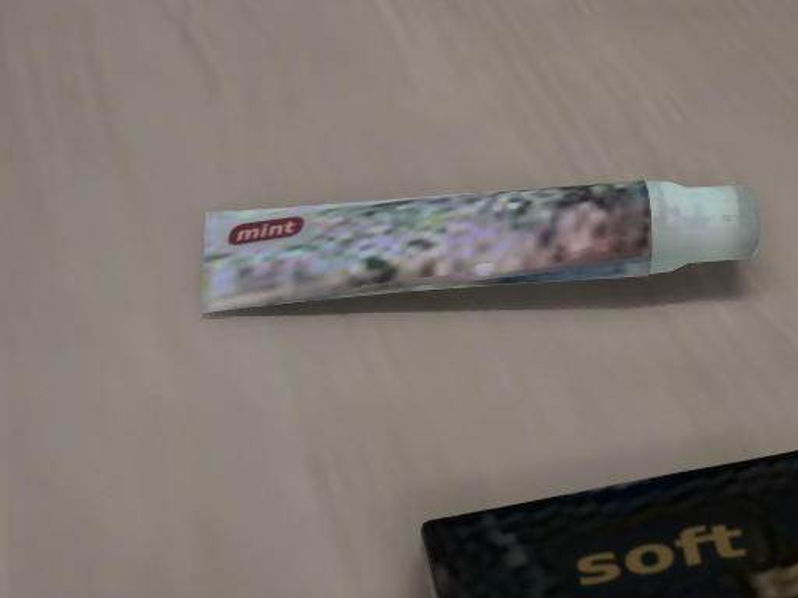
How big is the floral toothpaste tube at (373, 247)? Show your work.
Physical size ≈ 15.1 cm
Endpoints: (202, 262), (651, 225)
Size in pixels = √((651 - 202)² + (262 - 225)²) = 451 px
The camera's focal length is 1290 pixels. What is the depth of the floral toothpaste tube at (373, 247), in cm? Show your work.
Depth = focal length · physical size / size in pixels = 1290 · 15.1 / 451 = 43.2 cm
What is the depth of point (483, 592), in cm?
32.4
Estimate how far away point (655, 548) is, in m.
0.33
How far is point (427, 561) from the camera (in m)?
0.33
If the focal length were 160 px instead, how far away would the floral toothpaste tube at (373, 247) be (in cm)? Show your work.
Depth = focal length · physical size / size in pixels = 160 · 15.1 / 451 = 5.4 cm
